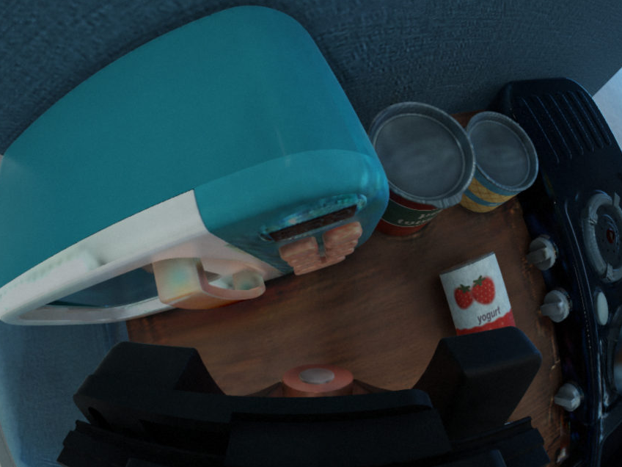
Is it the case that the stove knob seen at (558,304) is closer to the camera than pixel (144,350)? Reply YES or NO. NO
What's the depth to pixel (344,251)? A rough figure will do. 17 centimetres
Could you estimate how far pixel (23,421) is from the camera? A rough figure will do. 14 centimetres
Quick one: depth of pixel (505,220)? A rough figure will do. 22 centimetres
